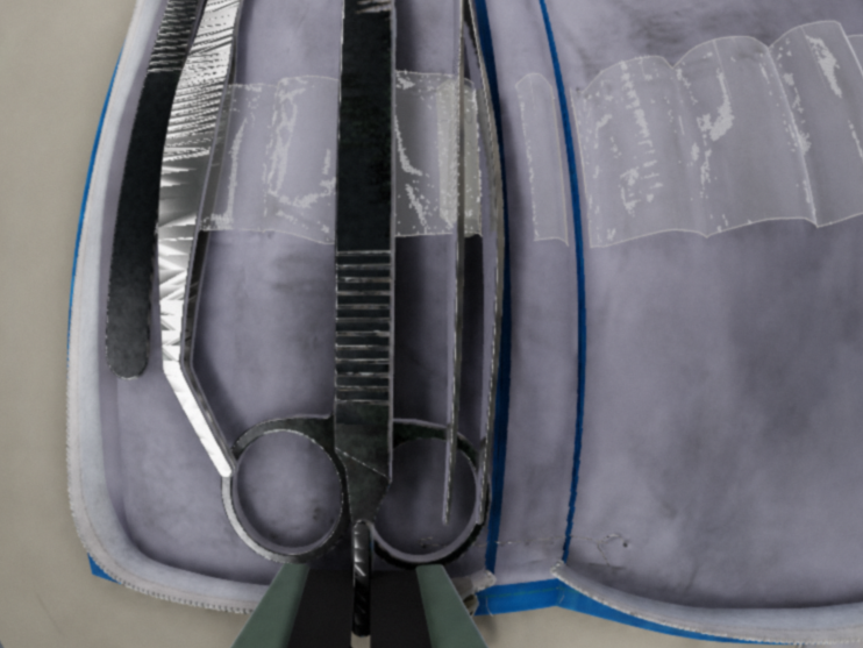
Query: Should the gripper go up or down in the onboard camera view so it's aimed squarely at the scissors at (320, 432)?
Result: up
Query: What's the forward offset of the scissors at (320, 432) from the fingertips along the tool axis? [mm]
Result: 5
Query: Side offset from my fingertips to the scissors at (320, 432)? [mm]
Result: left: 7
